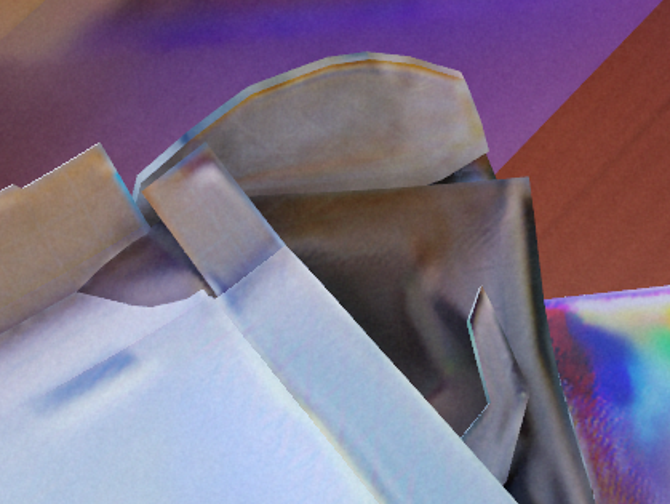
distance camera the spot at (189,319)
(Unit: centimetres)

The camera is 77.4 cm from the spot at (189,319).

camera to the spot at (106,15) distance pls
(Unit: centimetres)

191.4 cm.

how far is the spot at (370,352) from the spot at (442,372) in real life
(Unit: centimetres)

Around 2.3 cm, point to point.

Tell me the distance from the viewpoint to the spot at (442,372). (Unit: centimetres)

The camera is 76.5 cm from the spot at (442,372).

